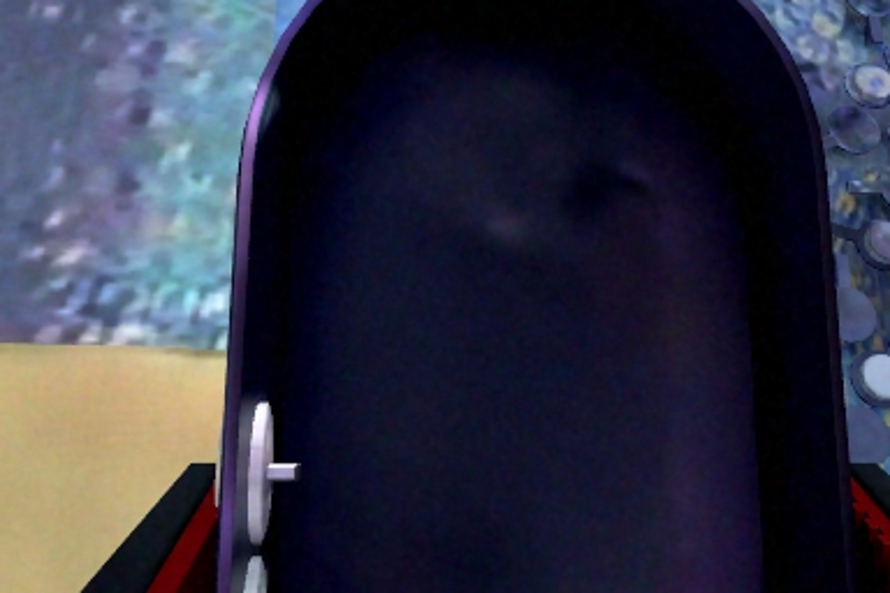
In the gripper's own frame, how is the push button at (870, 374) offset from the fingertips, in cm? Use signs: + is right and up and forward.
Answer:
9.2, -1.4, 9.8
